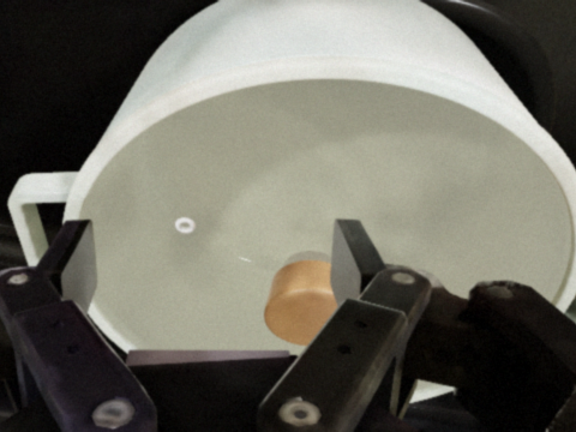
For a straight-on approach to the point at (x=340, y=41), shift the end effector 4.7 cm to the right and 5.4 cm up.
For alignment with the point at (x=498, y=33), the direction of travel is right.
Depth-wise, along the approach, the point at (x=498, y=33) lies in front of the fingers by 16.7 cm.
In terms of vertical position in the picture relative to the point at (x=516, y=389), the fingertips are further up.
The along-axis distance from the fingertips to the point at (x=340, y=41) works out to 6.4 cm.
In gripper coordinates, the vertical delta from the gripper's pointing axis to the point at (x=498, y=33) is 5.2 cm up.
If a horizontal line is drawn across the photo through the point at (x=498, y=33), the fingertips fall below it.
